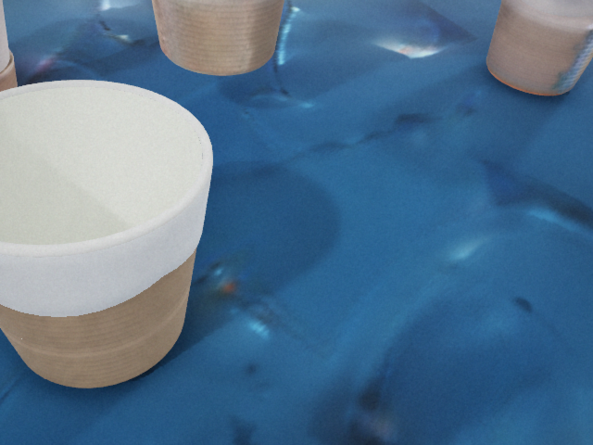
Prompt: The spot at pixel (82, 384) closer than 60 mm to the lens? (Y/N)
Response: N

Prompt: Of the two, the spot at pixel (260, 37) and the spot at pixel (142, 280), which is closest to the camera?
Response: The spot at pixel (142, 280)

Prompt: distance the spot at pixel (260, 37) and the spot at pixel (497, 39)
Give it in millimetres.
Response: About 171 mm

